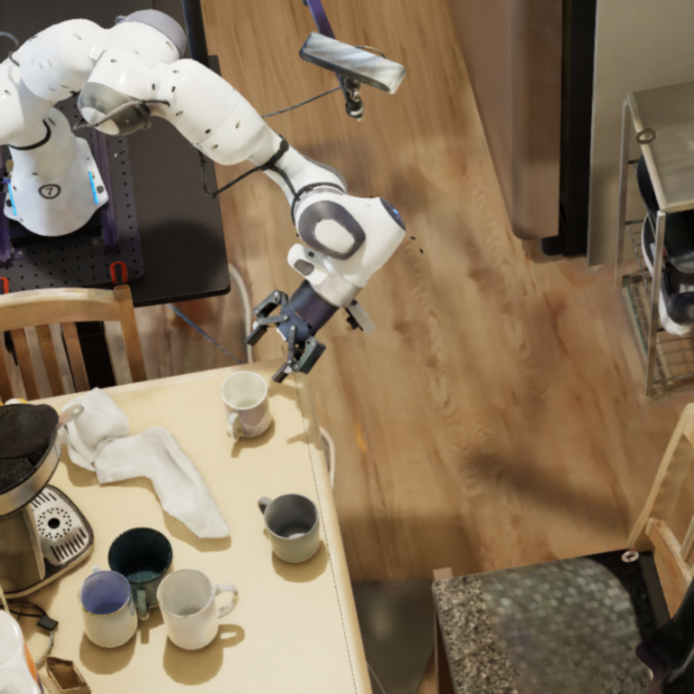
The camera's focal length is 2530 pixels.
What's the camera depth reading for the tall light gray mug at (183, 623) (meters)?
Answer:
4.01
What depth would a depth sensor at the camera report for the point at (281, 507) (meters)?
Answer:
4.17
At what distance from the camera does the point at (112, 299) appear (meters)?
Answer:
4.38
